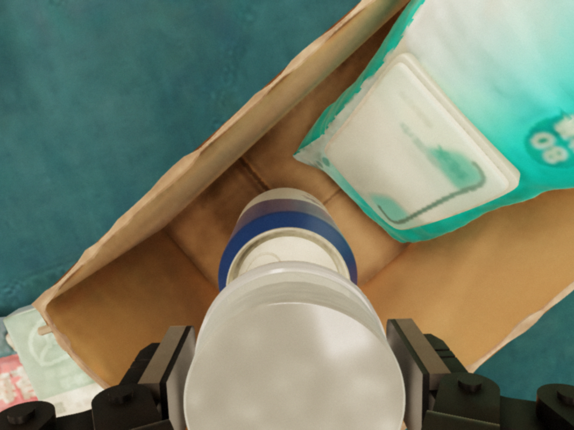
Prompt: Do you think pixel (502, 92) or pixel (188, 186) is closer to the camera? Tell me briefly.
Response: Pixel (502, 92) is closer to the camera.

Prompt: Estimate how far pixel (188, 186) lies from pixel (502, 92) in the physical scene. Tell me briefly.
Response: Close to 5.3 inches.

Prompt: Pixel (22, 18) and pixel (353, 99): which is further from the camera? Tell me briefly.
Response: Looks like pixel (22, 18).

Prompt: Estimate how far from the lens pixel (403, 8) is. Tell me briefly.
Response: It's roughly 11.9 inches from the lens.

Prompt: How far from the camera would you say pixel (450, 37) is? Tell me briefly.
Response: Looks like 6.5 inches.

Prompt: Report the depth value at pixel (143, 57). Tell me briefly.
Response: It's roughly 12.1 inches from the lens.

